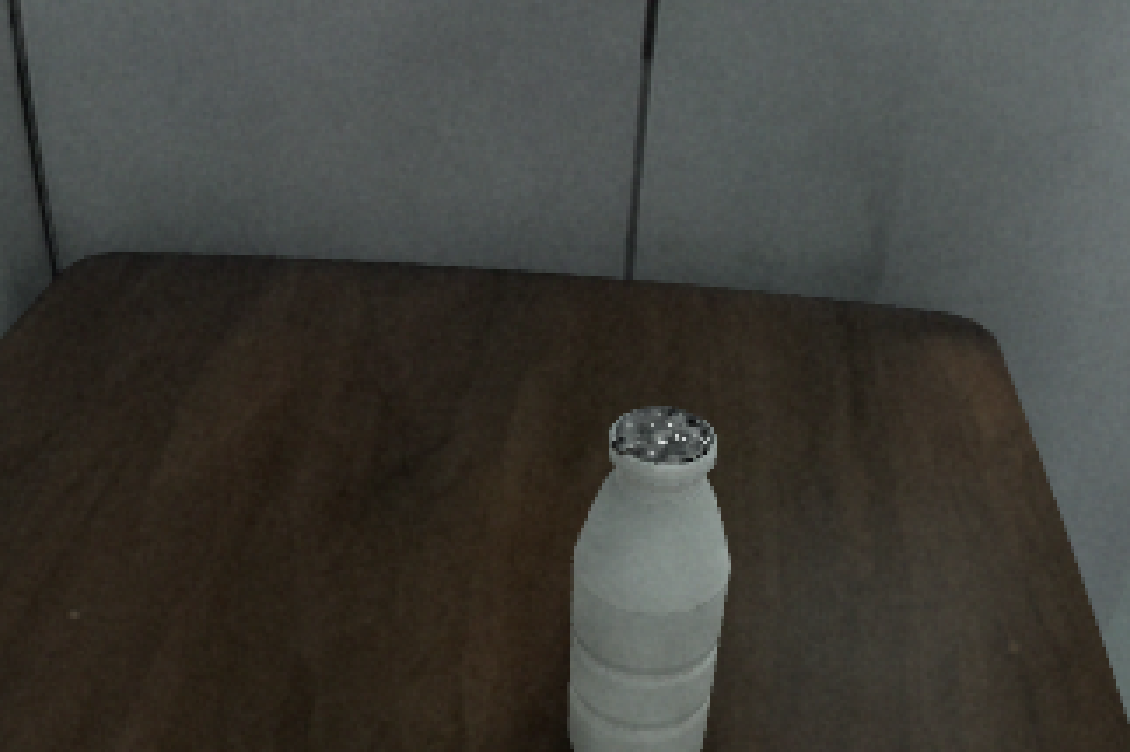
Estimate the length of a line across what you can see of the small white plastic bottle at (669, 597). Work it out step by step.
Physical size ≈ 4.6 cm
Edge pixels: (574, 591), (723, 601)
Size in pixels = √((723 - 574)² + (601 - 591)²) = 149 px
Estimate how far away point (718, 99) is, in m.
0.624
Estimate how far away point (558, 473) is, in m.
0.541
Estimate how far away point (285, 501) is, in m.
0.504
